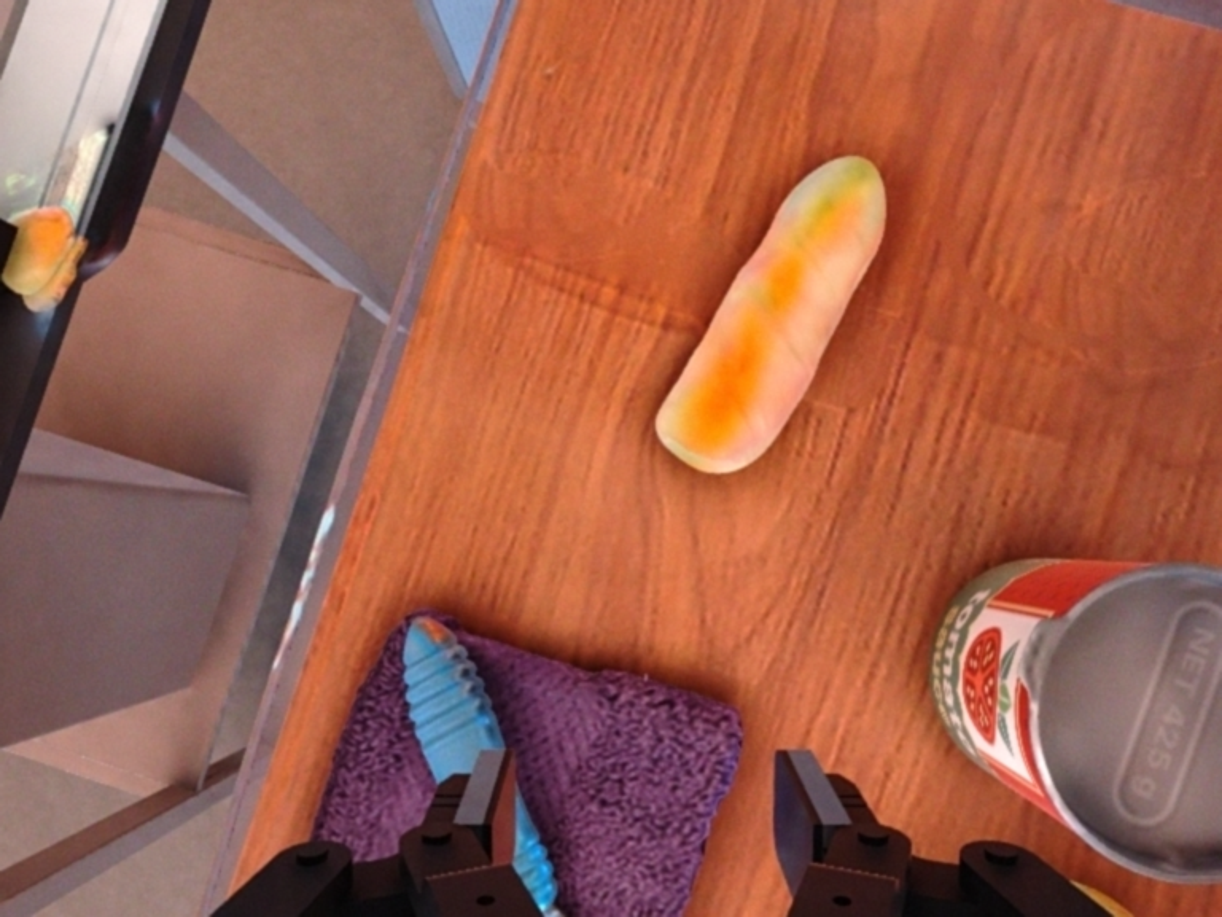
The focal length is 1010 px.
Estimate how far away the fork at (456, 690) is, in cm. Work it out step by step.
Physical size ≈ 2.1 cm
Endpoints: (410, 706), (483, 681)
Size in the image = √((483 - 410)² + (706 - 681)²) = 77 px
Depth = focal length · physical size / size in the image = 1010 · 2.1 / 77 = 27.5 cm
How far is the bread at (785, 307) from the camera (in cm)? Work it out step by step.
Physical size ≈ 9.8 cm
Endpoints: (693, 467), (870, 162)
Size in the image = √((870 - 693)² + (467 - 162)²) = 353 px
Depth = focal length · physical size / size in the image = 1010 · 9.8 / 353 = 28.0 cm
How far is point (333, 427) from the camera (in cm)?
103.8
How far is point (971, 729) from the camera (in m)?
0.257
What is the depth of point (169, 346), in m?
0.869
